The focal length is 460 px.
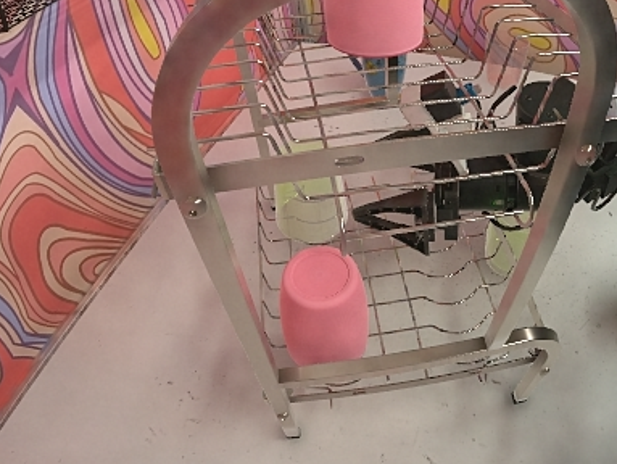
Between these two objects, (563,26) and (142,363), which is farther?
(142,363)

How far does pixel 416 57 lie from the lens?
86.2 centimetres

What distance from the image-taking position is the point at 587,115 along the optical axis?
15.0 centimetres

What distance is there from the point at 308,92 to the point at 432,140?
675 millimetres

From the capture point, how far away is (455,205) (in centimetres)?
38.8

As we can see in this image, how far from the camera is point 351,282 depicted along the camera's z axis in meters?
0.334

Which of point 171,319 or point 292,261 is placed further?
point 171,319

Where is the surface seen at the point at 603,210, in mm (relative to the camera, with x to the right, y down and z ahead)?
(417, -26, 553)

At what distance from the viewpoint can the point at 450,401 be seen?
418 mm

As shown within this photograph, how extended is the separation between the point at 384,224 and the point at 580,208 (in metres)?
0.336

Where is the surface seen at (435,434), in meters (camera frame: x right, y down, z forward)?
(0.125, 0.192, 0.398)

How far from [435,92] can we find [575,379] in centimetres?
32.7

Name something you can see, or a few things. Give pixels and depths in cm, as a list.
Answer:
- pink cup (335, 306): 32.7 cm

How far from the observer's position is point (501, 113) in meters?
0.713

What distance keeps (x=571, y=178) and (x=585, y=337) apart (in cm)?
35.9

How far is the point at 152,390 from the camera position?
1.480ft

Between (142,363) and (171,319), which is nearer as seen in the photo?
(142,363)

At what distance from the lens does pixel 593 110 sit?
0.149 meters
